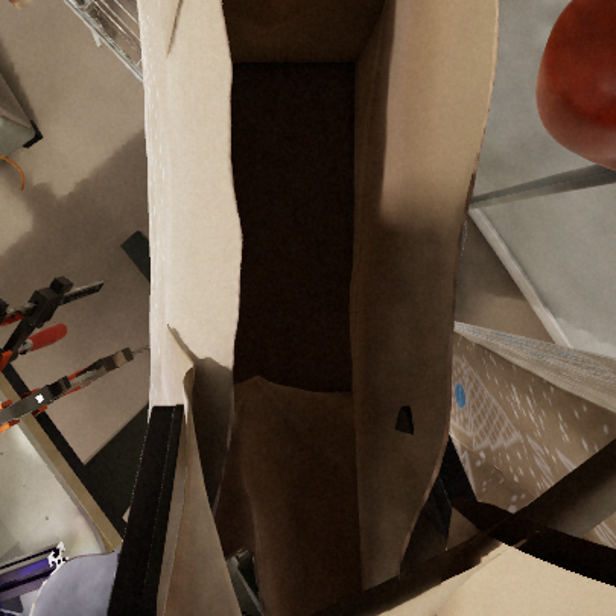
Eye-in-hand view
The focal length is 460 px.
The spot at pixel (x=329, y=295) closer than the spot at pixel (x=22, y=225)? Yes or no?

yes

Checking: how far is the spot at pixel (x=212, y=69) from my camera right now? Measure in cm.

About 9 centimeters from the camera.

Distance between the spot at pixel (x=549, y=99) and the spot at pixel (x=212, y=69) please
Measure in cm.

Roughly 7 centimeters in a straight line.

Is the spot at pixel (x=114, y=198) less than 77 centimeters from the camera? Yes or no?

no

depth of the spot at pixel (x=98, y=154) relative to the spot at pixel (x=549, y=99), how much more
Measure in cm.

About 138 centimeters further away.

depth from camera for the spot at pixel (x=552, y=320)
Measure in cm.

Somewhere near 144 centimeters.

